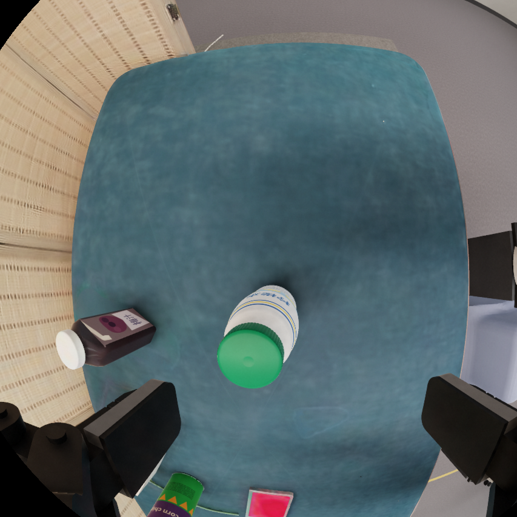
Query: how far do my fingers have to go to hit pixel (265, 214), each way
Use cm.
Result: left by 3.9 cm, then up by 12.3 cm, then forward by 25.5 cm
Query: How far to go forward till I'm level with the dark brown bottle near (133, 329)? Use cm.
Result: 20.6 cm
Query: how far left or right do the fingers have to go to be in line with the green cap near (243, 366)
Use cm.
Result: left by 3.2 cm
Query: how to center the jaws on pixel (356, 145)? left or right, up or down, how much
Use cm.
Result: right by 10.0 cm, then up by 23.8 cm
Query: how far left-right is the dark brown bottle near (133, 329) relative to the hand
Use cm.
Result: left by 22.2 cm
Query: Could you tell me the side and height adjustment to line the gripper up with pixel (414, 439)? Use cm.
Result: right by 22.5 cm, then down by 28.3 cm
Query: How far past the fingertips, in the pointing direction, is the green cap near (243, 366)? Use cm.
Result: 6.3 cm
